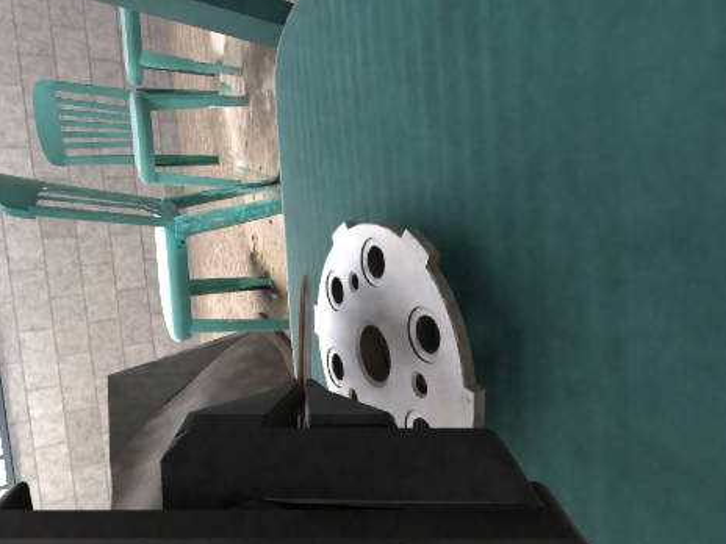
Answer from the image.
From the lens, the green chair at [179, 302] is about 118.4 cm away.
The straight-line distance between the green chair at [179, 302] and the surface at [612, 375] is 119.5 cm.
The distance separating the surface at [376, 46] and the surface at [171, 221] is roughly 102.8 cm.
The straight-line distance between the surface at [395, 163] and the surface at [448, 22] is 6.4 cm.
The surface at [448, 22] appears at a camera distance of 18.2 cm.
